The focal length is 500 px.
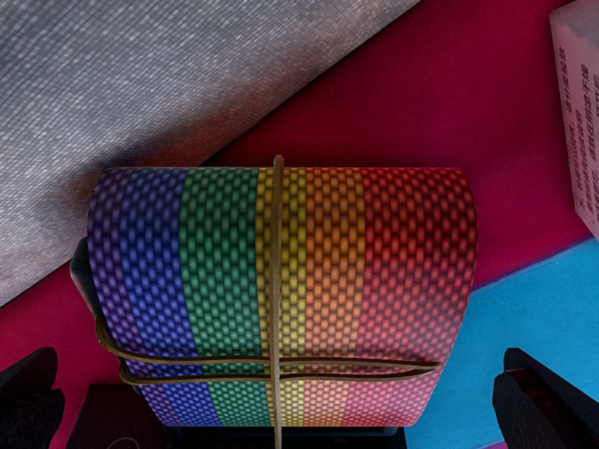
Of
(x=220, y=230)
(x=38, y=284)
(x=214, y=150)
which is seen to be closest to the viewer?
(x=220, y=230)

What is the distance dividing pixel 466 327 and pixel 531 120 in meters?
0.06

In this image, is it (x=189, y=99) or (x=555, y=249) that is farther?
(x=555, y=249)

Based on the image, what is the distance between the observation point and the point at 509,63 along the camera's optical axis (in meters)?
0.08

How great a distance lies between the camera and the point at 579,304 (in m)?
0.11

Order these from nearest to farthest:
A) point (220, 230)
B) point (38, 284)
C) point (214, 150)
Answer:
point (220, 230) → point (214, 150) → point (38, 284)

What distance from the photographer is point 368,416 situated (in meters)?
0.10

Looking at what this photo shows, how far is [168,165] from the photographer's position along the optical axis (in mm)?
84

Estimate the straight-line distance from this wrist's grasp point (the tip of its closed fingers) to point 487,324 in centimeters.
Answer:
5.2

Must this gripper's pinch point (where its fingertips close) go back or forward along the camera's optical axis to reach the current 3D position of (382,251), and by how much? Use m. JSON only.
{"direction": "back", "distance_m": 0.033}

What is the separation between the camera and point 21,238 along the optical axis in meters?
0.08

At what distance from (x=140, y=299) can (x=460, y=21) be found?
0.205 ft

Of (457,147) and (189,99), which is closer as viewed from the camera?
(189,99)

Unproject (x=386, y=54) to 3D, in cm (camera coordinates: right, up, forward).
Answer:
(1.4, 2.7, 7.8)

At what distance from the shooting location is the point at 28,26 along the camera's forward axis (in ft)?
0.15

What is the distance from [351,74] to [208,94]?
0.97 inches

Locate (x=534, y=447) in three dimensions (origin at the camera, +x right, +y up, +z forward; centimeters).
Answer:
(3.6, -3.4, 7.6)

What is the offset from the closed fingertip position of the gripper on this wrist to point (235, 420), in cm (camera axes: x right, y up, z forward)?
(-0.9, -1.7, 0.2)

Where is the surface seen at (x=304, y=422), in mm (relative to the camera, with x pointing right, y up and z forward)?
(1, -41, 102)

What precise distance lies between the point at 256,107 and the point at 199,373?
0.04 metres

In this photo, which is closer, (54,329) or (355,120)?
(355,120)

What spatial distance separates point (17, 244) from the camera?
8.2 cm

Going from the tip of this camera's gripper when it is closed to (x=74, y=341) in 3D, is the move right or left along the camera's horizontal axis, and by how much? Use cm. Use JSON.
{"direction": "left", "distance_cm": 5.2}

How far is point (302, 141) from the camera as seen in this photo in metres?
0.09

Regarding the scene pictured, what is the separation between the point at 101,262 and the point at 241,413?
0.05 meters

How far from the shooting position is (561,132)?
8.6cm

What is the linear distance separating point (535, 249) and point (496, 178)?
2.2 cm
